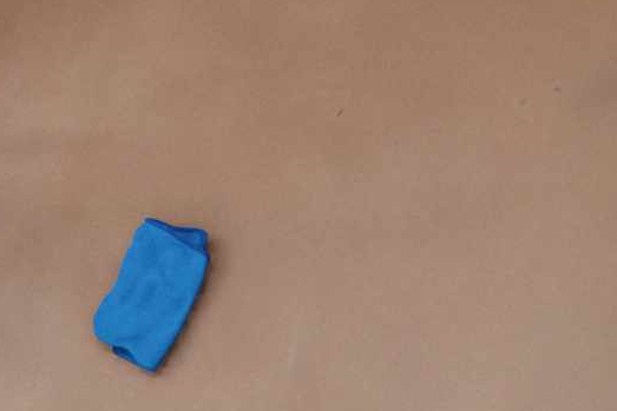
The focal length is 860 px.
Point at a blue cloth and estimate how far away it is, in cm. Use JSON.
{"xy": [153, 259], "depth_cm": 97.5}
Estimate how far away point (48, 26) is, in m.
1.32
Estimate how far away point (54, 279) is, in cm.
108.7
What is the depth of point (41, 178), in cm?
118.2
